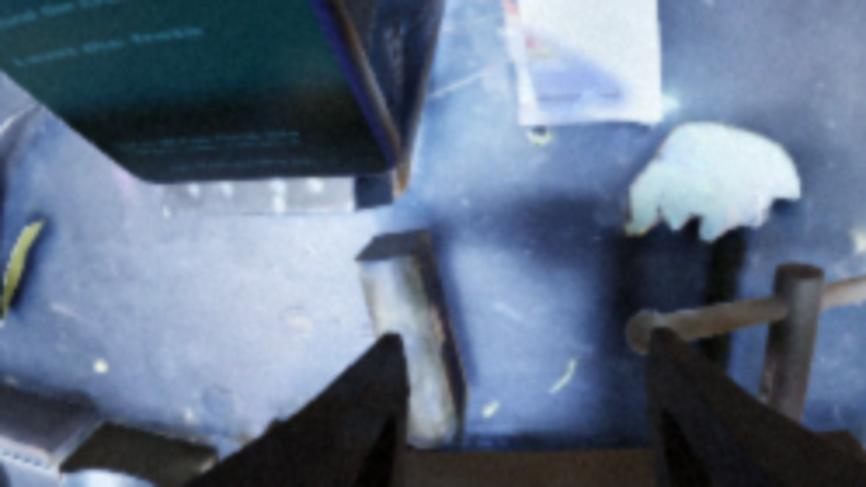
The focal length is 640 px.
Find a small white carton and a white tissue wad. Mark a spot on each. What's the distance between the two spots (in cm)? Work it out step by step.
Small white carton: at (620, 74), depth ≈ 18.3 cm
White tissue wad: at (700, 165), depth ≈ 19.3 cm
Difference in the image plane ≈ 3.7 cm
Depth difference = 19.3 - 18.3 = 1.0 cm
Total distance = sqrt(difference in the image plane^2 + depth difference^2) = sqrt(3.7^2 + 1.0^2) = 3.8 cm
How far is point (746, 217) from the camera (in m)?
0.200
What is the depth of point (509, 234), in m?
0.212
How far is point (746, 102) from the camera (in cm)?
20.1
